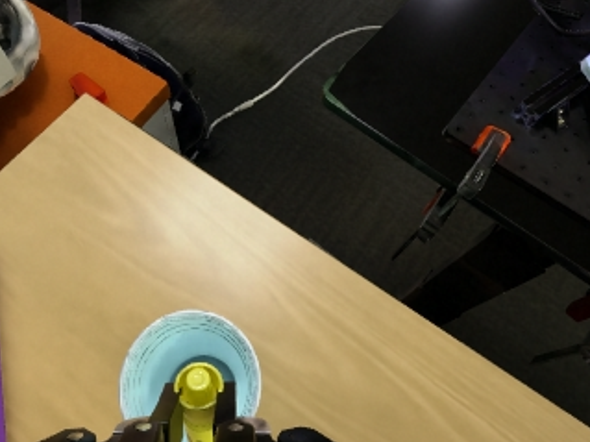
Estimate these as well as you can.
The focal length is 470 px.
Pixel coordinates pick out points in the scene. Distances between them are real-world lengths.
pixel column 328, row 359 to pixel column 167, row 172 straight line - 25.4 cm.
straight-line distance pixel column 503, row 322 to pixel column 330, row 193 - 55.3 cm.
measured depth of pixel column 167, row 172 - 49.9 cm.
farther of pixel column 150, row 61 and pixel column 311, row 233 - Pixel column 311, row 233.
range to pixel column 328, row 359 - 44.5 cm.
camera range to pixel column 330, row 193 - 137.5 cm.
distance camera to pixel column 431, row 378 - 45.0 cm.
estimated depth of pixel column 503, row 322 - 128.5 cm.
